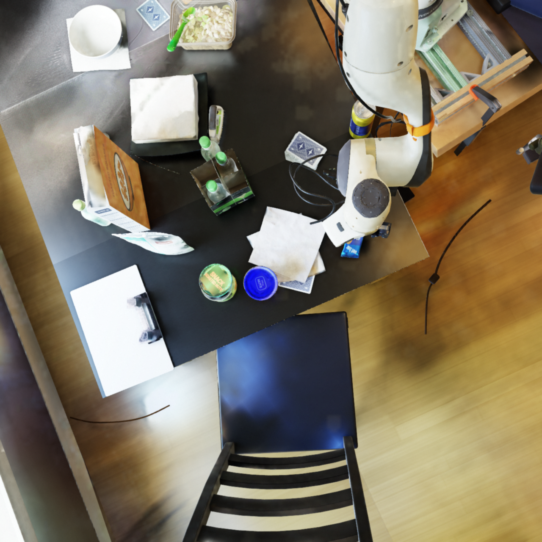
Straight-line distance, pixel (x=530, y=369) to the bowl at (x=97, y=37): 190 cm.
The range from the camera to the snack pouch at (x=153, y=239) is 122 cm.
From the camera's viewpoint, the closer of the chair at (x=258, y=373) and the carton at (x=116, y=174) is the carton.
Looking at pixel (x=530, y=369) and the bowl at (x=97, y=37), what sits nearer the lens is the bowl at (x=97, y=37).
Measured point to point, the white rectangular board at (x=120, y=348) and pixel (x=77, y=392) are 91 cm apart.
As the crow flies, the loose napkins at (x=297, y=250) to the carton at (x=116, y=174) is 49 cm.
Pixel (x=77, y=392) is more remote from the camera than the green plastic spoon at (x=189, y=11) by 73 cm.
